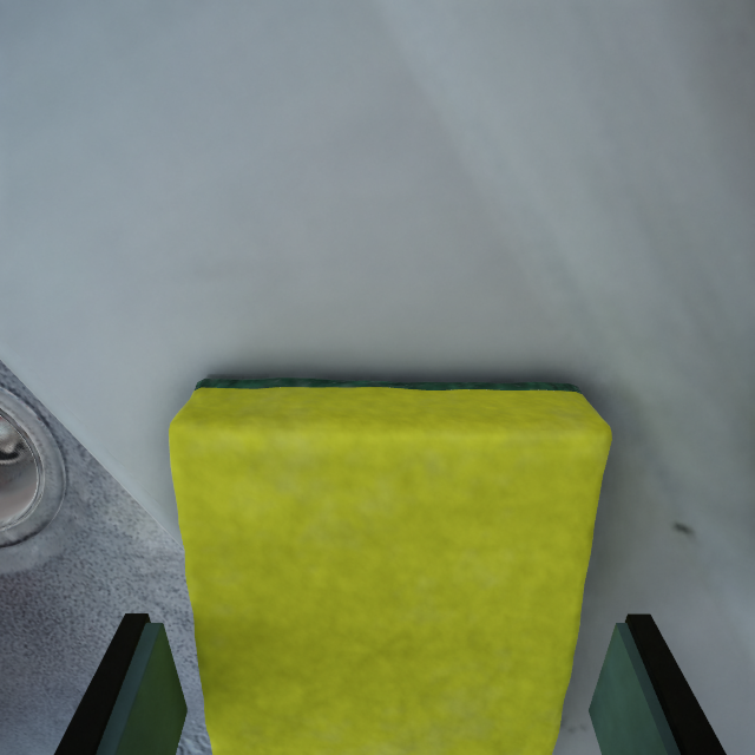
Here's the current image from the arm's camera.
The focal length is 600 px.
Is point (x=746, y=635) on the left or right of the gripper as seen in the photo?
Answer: right
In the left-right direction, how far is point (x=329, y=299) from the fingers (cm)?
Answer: left by 1.1 centimeters
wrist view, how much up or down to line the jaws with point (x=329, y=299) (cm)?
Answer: up by 6.5 centimeters
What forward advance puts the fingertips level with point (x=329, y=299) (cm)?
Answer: 3.0 centimeters
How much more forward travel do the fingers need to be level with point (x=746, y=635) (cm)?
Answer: 1.8 centimeters
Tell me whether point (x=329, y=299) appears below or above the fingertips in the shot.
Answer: above
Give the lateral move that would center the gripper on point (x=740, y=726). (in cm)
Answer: right by 9.1 centimeters
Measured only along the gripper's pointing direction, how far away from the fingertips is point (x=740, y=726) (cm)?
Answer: 1.5 centimeters
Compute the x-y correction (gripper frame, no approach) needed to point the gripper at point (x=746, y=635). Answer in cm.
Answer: right by 8.4 centimeters, then down by 1.5 centimeters
